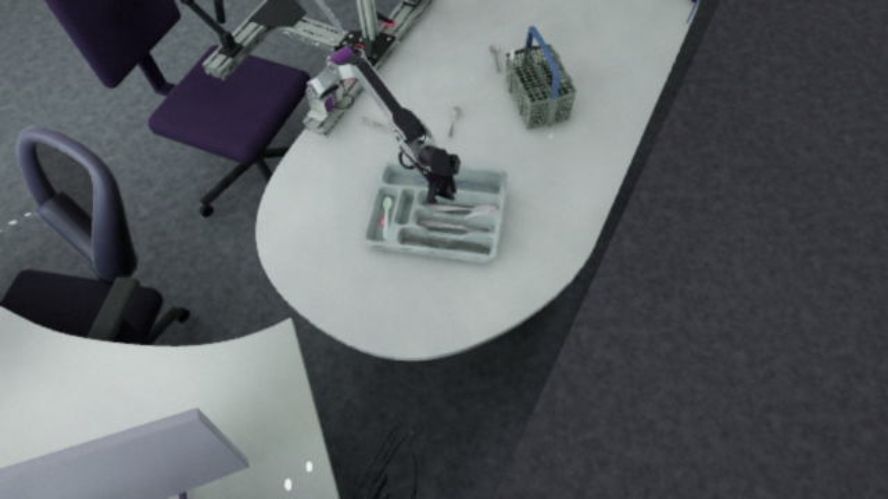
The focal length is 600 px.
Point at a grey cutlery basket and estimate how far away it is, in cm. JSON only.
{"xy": [539, 78], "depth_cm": 181.0}
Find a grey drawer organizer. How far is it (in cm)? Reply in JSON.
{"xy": [484, 193], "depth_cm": 164.6}
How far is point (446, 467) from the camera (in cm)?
205.3
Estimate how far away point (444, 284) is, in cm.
157.6
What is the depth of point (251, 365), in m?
1.480
